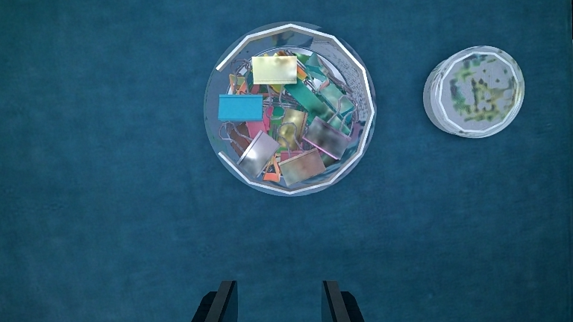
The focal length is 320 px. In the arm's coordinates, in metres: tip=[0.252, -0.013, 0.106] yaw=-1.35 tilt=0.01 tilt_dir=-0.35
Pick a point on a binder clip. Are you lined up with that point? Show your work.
Binder clip: at (238, 106)
Spot straight below the gripper: (281, 229)
Error right in the image ≈ -0.024 m
Error up in the image ≈ 0.094 m
Image right, in the arm's axes = (cos(yaw), sin(yaw)) = (cos(-1.35), sin(-1.35)) = (0.219, -0.976)
Image up, in the arm's axes = (-sin(yaw), cos(yaw)) = (0.976, 0.219)
Move = error right × image right + error up × image up = -0.024 × (0.219, -0.976) + 0.094 × (0.976, 0.219) = (0.086, 0.044) m
New position = tip + move = (0.252, -0.013) + (0.086, 0.044) = (0.338, 0.031) m
Distance to move = √(0.086² + 0.044²) = 0.097 m
Lined up (within 0.02 m)? 0.097 ≥ 0.02, so no
